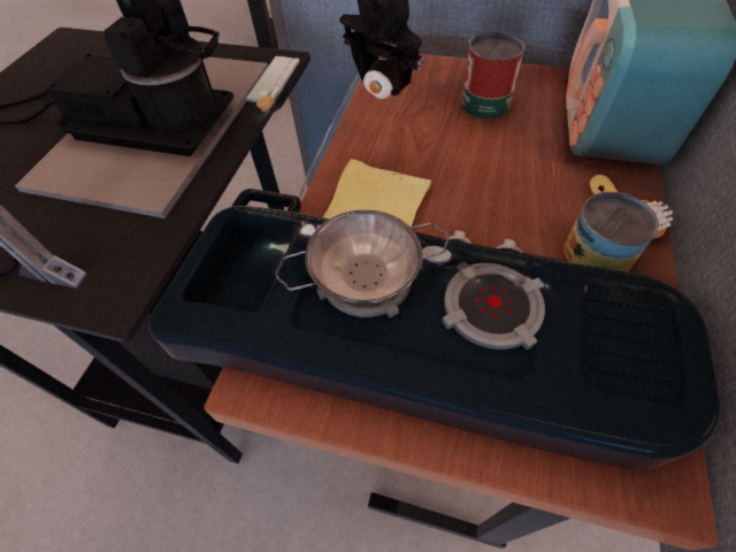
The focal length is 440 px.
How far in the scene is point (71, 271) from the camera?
0.47 m

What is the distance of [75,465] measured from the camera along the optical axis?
1.05 m

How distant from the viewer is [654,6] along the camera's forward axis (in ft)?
1.42

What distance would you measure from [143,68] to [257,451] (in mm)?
856

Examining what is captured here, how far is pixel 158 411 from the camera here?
93.3 centimetres

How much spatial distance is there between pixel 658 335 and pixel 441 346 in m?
0.17

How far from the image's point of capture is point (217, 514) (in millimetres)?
975

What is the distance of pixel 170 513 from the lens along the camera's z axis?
3.217ft

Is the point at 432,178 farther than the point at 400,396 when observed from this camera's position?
Yes

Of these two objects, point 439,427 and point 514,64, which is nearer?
point 439,427

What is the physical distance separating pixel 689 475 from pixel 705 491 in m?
0.01

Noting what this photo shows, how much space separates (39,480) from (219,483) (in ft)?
1.40

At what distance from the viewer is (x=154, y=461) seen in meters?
1.04

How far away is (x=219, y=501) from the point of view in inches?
38.97

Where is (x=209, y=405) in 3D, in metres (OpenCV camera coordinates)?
(-0.135, 0.111, 0.379)

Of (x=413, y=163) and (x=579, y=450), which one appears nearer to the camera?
(x=579, y=450)

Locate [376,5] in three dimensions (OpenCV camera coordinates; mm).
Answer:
(8, -245, 401)

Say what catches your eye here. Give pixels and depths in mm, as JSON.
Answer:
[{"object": "red tomato sauce can", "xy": [485, 90], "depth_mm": 554}, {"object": "dark teal toy stove", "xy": [551, 342], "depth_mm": 350}, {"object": "silver metal bowl", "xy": [380, 246], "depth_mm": 405}]
